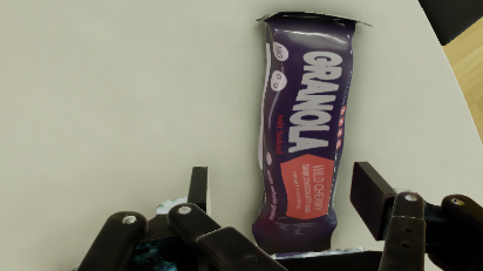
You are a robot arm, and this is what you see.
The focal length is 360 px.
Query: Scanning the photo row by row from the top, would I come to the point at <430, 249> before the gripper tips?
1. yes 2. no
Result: 2
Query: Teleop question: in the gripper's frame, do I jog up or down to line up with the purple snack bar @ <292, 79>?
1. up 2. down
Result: 1
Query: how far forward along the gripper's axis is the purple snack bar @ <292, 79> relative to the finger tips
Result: 0.6 in.
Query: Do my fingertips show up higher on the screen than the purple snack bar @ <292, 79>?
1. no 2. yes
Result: 1
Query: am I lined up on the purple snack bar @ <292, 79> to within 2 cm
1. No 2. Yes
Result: 1
